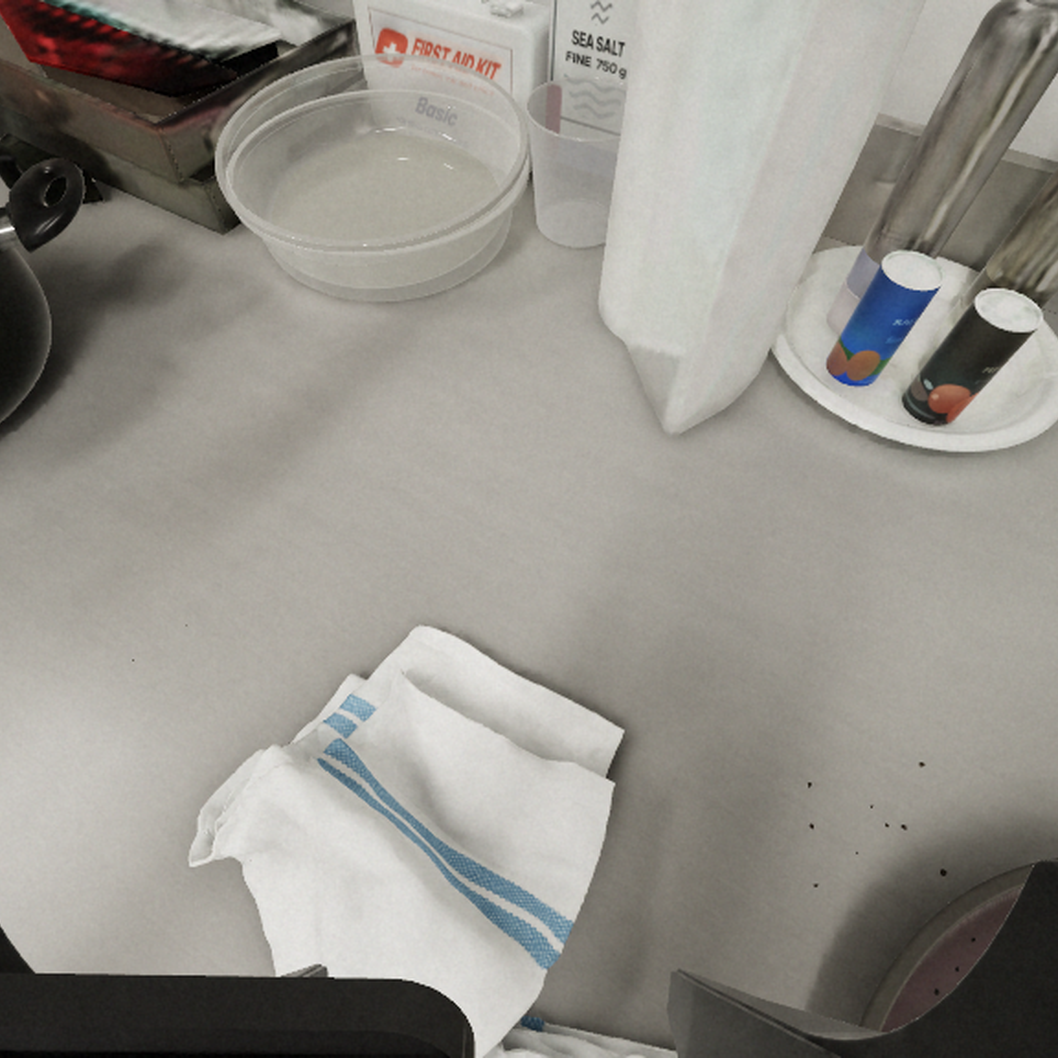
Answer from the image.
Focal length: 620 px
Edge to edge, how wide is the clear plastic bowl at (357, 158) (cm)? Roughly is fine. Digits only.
25

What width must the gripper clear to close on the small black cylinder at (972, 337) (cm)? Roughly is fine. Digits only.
4

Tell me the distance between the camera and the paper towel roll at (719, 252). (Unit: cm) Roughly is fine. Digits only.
33

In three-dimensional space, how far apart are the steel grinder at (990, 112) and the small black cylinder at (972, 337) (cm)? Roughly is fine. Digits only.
13

